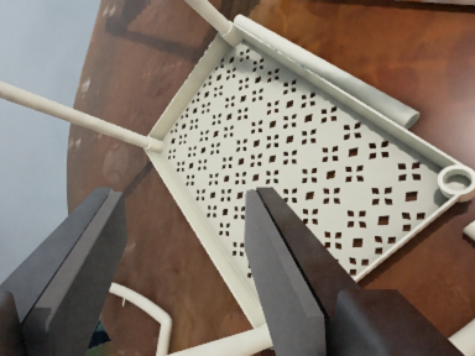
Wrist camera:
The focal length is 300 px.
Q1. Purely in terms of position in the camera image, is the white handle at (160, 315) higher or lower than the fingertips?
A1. lower

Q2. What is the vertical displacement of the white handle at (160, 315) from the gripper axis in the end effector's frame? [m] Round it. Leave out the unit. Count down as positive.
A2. 0.25

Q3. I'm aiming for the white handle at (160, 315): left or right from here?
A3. left

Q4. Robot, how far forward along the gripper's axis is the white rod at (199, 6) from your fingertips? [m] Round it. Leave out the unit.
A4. 0.30

